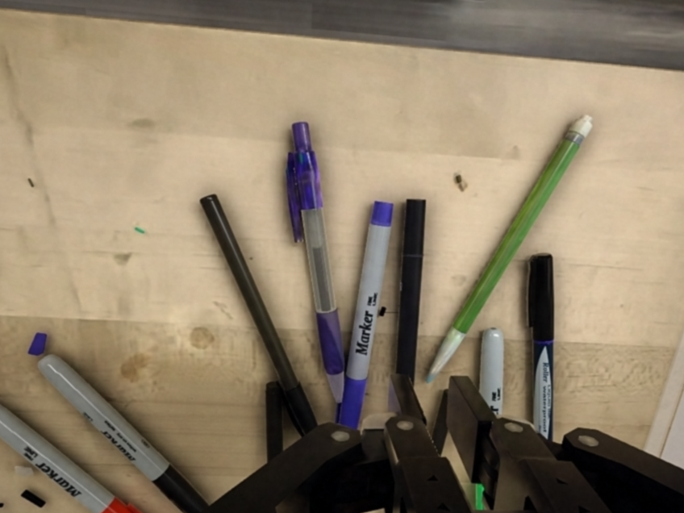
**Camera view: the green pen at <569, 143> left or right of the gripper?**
Right.

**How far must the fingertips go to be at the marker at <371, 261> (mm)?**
Around 74 millimetres.

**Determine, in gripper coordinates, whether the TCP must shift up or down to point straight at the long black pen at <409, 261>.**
Up.

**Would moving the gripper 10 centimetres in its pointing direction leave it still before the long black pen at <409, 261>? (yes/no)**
No.

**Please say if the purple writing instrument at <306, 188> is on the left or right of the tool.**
Left.

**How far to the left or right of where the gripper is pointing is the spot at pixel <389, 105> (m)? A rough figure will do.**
Left 0.01 metres.

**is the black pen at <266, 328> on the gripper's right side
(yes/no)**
No.

